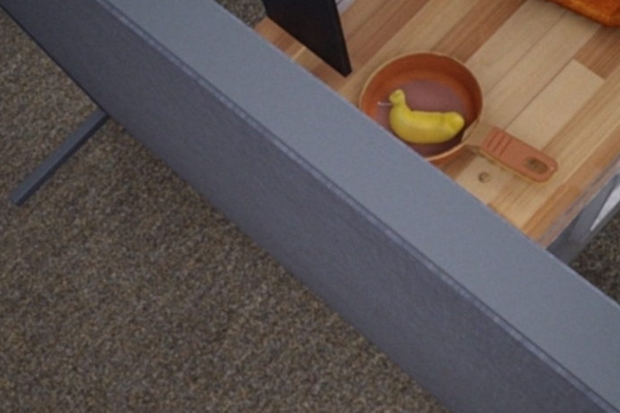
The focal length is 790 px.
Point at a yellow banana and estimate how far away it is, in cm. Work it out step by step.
Position in the image: (409, 120)
Edges: (391, 110), (454, 135)
Apparent size = √((454 - 391)² + (135 - 110)²) = 68 px
True size ≈ 5.0 cm
Depth = focal length · true size / apparent size = 790 · 5.0 / 68 = 58.1 cm
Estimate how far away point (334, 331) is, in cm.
110.5
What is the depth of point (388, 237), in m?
0.33
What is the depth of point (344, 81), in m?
0.62
